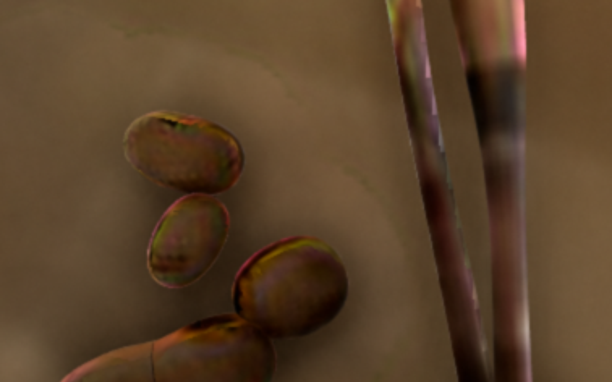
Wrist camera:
The estimated depth of the small peanut @ column 169, row 259 from the camera is 10.1 cm.
The estimated depth of point column 70, row 376 from the camera is 9.6 cm.
The estimated depth of the brown nut @ column 303, row 301 from the camera is 9.2 cm.
The estimated depth of the short peanut @ column 212, row 154 from the camera is 10.3 cm.
The estimated depth of point column 323, row 165 from the camera is 11.5 cm.
